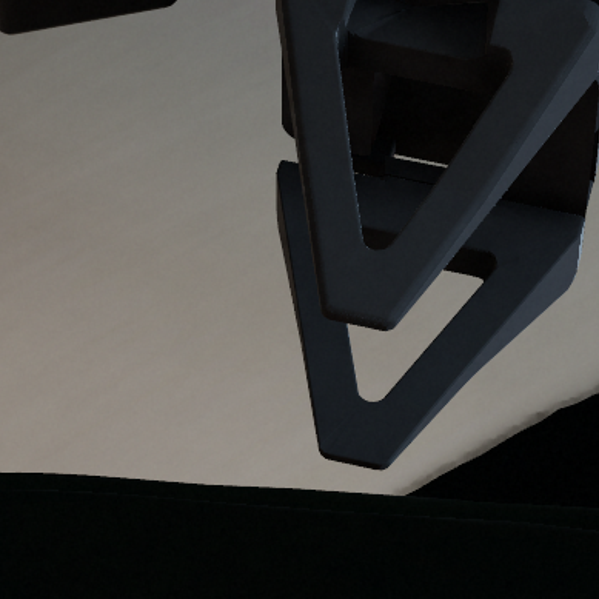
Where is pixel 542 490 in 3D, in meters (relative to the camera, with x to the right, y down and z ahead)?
(0.065, 0.051, 1.058)

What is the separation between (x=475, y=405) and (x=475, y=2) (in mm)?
285

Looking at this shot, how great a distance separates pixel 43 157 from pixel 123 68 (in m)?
0.038

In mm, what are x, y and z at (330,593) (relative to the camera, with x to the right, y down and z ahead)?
(6, 57, 772)

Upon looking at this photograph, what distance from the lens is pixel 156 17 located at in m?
1.152

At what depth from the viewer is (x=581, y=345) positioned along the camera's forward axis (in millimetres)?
1088

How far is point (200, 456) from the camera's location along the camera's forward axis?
106.9cm

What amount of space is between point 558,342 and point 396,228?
234 mm

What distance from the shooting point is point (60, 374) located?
108.4cm

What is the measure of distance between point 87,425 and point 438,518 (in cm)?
30.1

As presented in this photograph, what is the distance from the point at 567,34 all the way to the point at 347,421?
0.096 meters

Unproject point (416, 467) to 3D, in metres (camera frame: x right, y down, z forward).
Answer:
(0.031, 0.045, 1.067)

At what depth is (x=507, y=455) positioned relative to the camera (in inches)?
41.91

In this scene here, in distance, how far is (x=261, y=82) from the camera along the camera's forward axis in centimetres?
113.8

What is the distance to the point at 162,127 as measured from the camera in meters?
1.130

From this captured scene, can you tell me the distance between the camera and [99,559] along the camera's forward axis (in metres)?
0.774

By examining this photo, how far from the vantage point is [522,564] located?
0.777 meters
